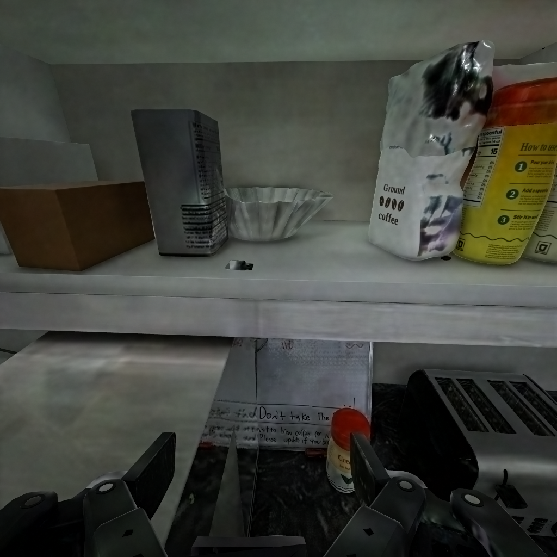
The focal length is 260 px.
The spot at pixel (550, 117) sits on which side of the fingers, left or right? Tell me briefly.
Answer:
I'm going with right.
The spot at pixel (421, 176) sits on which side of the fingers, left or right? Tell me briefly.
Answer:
I'm going with right.
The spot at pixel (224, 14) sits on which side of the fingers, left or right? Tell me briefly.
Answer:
I'm going with left.
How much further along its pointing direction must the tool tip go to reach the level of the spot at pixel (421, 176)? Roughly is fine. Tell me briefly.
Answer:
5 inches along the approach axis.
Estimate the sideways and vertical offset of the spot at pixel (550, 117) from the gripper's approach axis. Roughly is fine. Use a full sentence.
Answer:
It's 10 inches right and 9 inches up in the gripper's frame.
